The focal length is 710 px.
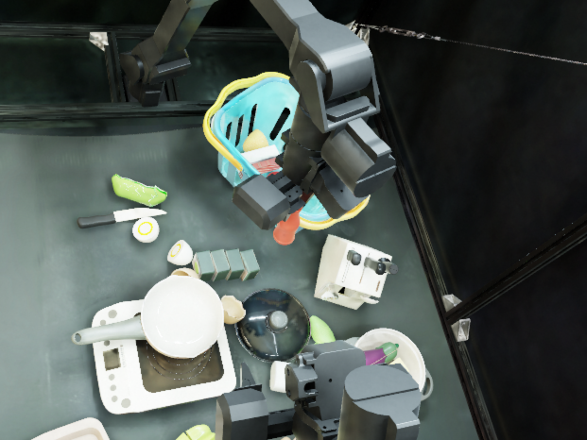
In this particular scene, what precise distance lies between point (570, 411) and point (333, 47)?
23.08 inches

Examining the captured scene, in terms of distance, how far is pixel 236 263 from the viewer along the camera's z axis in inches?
42.04

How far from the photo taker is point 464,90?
110.2 cm

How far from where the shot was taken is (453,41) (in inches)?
42.85

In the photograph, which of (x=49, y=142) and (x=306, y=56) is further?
(x=49, y=142)

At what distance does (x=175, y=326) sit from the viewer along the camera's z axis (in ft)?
3.266

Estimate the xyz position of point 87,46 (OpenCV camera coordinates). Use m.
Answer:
(-0.357, -0.300, 1.213)

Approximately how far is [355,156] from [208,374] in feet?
1.377

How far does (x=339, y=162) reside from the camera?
73.8 cm

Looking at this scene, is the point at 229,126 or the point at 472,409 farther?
the point at 229,126

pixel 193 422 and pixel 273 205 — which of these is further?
pixel 193 422

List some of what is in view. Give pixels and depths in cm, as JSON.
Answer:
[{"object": "toy frying pan", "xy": [181, 328], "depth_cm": 99.7}, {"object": "black round toy pot lid", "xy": [284, 318], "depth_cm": 105.7}, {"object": "green long vegetable", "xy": [130, 190], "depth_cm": 107.8}]

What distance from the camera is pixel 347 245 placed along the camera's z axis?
1027mm

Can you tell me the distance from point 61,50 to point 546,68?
2.557 ft

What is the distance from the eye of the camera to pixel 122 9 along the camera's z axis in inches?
50.31

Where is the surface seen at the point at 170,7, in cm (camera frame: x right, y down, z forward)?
(-16.7, -29.0, 95.3)

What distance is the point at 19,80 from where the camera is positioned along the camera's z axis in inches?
44.98

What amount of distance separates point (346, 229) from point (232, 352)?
11.73 inches
